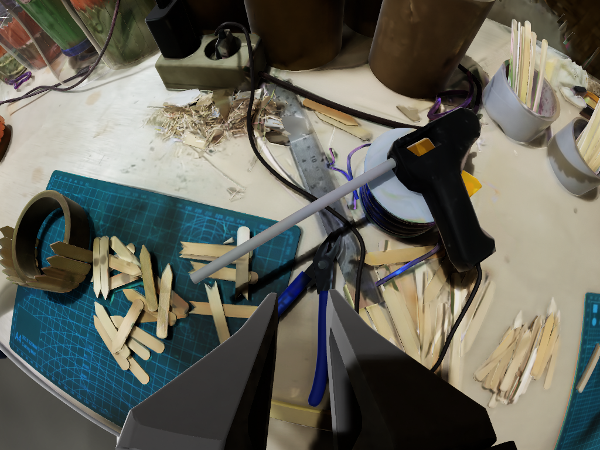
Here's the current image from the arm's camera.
Input: how far away is the spot at [70, 115] from the camera in this shot
[1] 6.6 in
[2] 3.8 in
[3] 11.6 in
[4] 2.2 in
Output: [3]
Input: Where along the depth axis is the wooden stick at pixel [153, 297], counting from the camera?
[1] 17.6 in
[2] 8.8 in
[3] 4.4 in
Output: [2]
Input: farther from camera: the hot glue gun at pixel [443, 152] or the wooden strip at pixel [243, 282]?
[1] the hot glue gun
[2] the wooden strip
Output: [2]
Input: What's the spatial distance between the metal ruler at pixel [296, 123] and the wooden strip at pixel [243, 282]?
[1] 3.9 in
[2] 5.9 in
Output: [2]
Input: Would you say the metal ruler at pixel [296, 123] is behind the spot at [215, 311], depth-wise, from the camera's view?
[1] No
[2] Yes
Output: [2]
